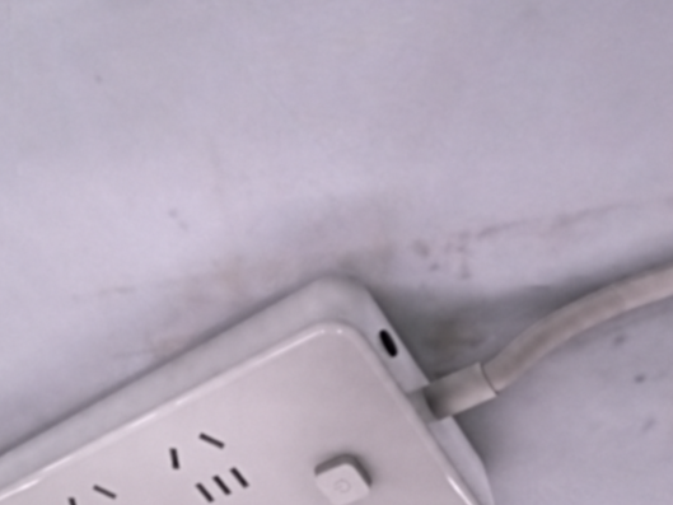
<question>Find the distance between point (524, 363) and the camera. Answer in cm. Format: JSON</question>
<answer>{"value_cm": 16.8}</answer>
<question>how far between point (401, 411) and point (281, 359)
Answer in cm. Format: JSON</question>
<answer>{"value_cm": 3.3}</answer>
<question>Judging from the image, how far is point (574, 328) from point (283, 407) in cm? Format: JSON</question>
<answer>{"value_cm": 7.9}</answer>
